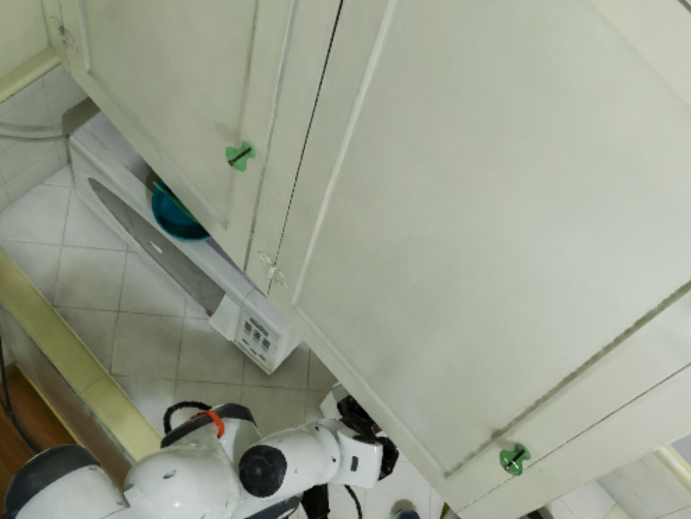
the point at column 59, row 176 camera range (feet) = 6.7
closest to lens, the point at column 78, row 136 or the point at column 68, row 495 = point at column 68, row 495
closest between the point at column 342, row 480 and the point at column 197, row 363 = point at column 342, row 480
distance from camera to the point at column 676, row 461 (feet) = 5.7
the point at column 676, row 461 → the point at column 68, row 495 length (feet) = 3.0
viewer distance to the point at column 32, row 251 (feet) = 6.6
